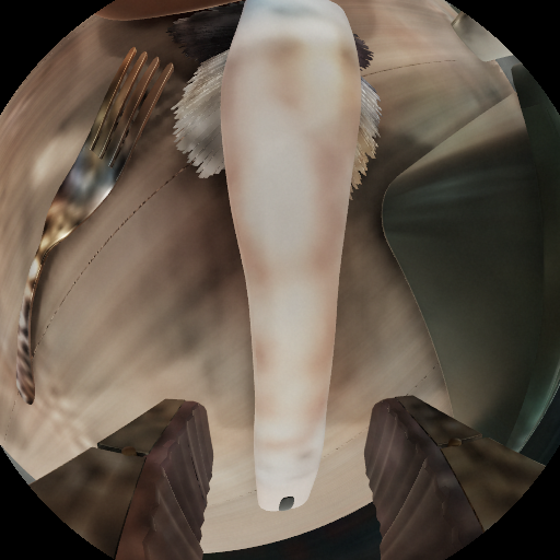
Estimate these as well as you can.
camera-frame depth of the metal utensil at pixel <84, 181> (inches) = 2
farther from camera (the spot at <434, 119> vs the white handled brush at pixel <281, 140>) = spot at <434, 119>
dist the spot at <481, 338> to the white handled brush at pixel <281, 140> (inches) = 3
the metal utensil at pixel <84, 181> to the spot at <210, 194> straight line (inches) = 2
